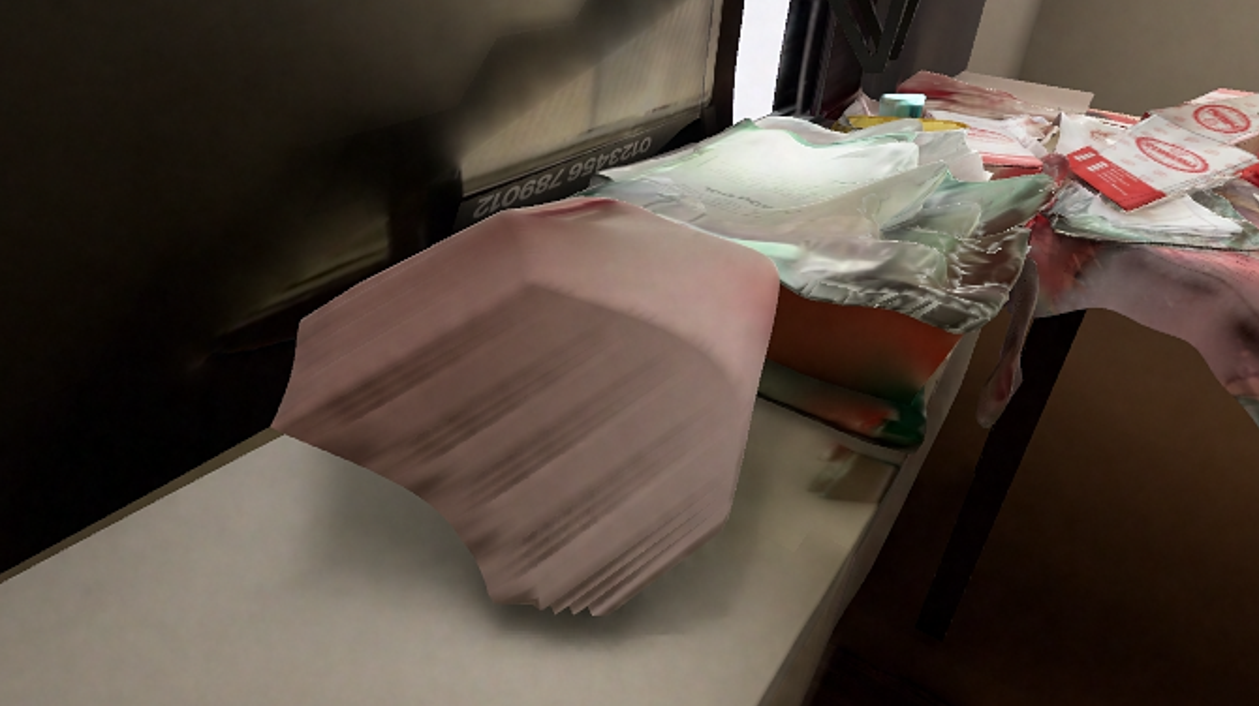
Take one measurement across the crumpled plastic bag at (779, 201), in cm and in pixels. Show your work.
Actual span ~ 24.5 cm
Edge pixels: (645, 169), (1024, 260)
Span in the image = sqrt((1024 - 645)**2 + (260 - 169)**2) = 390 px
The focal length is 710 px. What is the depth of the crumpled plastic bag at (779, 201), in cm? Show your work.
Distance from the camera = focal length * actual span / span in the image = 710 * 24.5 / 390 = 44.6 cm
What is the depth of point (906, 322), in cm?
39.2
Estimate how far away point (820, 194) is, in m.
0.486
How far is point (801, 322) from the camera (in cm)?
41.9
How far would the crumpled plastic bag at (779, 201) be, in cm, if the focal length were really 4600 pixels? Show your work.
Distance from the camera = focal length * actual span / span in the image = 4600 * 24.5 / 390 = 289.0 cm
